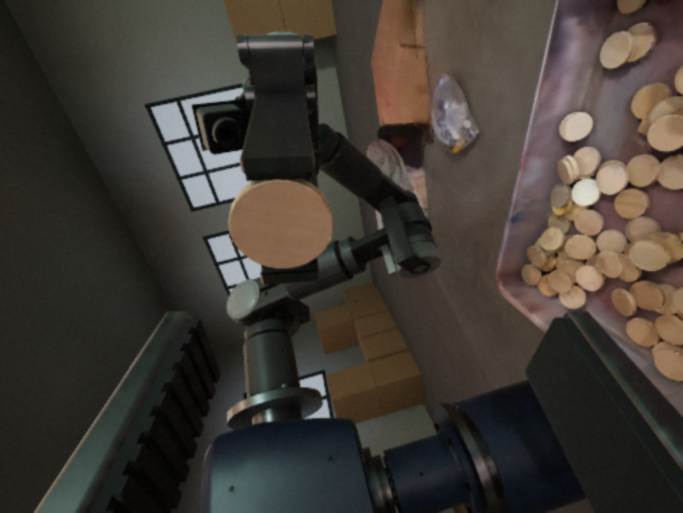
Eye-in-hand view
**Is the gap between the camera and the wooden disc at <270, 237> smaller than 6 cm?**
no

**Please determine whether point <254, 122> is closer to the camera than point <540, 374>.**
no

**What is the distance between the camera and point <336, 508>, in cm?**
approx. 45.6 cm

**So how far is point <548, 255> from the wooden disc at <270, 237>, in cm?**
approx. 50.9 cm

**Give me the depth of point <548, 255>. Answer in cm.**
approx. 49.9 cm

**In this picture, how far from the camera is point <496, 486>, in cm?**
approx. 47.4 cm

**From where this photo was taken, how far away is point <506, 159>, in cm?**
approx. 152.6 cm

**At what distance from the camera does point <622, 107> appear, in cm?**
approx. 38.1 cm

